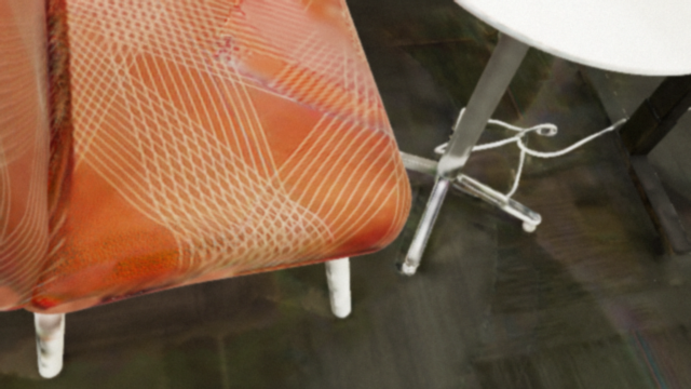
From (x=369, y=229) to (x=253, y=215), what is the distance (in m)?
0.175

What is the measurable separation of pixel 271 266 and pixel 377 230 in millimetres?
168

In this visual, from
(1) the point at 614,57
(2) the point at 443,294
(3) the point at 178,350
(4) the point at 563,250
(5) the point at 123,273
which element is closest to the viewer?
(1) the point at 614,57

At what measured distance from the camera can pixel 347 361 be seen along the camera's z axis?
126.1cm

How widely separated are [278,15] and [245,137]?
267mm

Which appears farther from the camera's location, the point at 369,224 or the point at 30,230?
the point at 369,224

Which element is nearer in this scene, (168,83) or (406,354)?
(168,83)

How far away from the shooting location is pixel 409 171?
1.541 meters

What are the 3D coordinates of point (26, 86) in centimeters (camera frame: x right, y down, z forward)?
(-41.2, -13.9, 79.5)

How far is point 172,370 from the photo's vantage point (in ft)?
3.934

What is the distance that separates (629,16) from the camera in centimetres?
79.1

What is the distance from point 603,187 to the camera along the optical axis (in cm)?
161.0

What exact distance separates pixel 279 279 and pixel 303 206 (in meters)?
0.483

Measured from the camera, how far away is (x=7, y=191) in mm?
672

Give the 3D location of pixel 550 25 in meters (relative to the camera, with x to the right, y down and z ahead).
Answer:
(0.251, -0.208, 0.755)

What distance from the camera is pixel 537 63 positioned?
5.977ft

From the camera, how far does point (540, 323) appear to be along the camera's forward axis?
1.374 metres

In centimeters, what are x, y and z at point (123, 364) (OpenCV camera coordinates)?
(-43.0, 32.9, 119.0)

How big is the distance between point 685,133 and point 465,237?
2.620 ft

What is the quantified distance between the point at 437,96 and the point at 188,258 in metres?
1.023

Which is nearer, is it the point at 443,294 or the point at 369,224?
the point at 369,224

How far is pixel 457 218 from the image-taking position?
148.8 centimetres

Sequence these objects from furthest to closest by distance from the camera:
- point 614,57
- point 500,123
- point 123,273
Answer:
1. point 500,123
2. point 123,273
3. point 614,57
